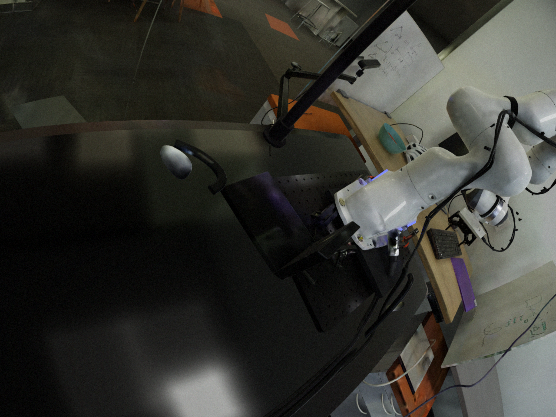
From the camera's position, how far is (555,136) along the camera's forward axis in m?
0.35

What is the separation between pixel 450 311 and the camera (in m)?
0.81

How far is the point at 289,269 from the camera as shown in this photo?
1.216 ft

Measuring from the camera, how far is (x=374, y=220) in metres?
0.49

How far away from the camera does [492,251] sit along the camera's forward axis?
3.967 feet

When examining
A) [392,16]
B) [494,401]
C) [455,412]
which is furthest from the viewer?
[455,412]

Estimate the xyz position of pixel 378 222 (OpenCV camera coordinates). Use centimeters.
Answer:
(20.3, 2.8, 48.9)

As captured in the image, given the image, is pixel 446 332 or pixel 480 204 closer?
pixel 480 204

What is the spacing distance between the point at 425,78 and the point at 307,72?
3.571 ft

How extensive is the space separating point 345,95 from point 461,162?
90.8cm

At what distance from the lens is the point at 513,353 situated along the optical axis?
3.324 ft

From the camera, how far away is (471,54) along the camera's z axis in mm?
1142

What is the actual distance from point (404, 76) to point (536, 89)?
2.990 feet

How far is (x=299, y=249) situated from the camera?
434mm

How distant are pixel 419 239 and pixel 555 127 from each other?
1.406ft

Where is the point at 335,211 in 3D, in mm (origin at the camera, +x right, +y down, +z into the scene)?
(120, 6, 528)

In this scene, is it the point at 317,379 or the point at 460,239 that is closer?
the point at 317,379
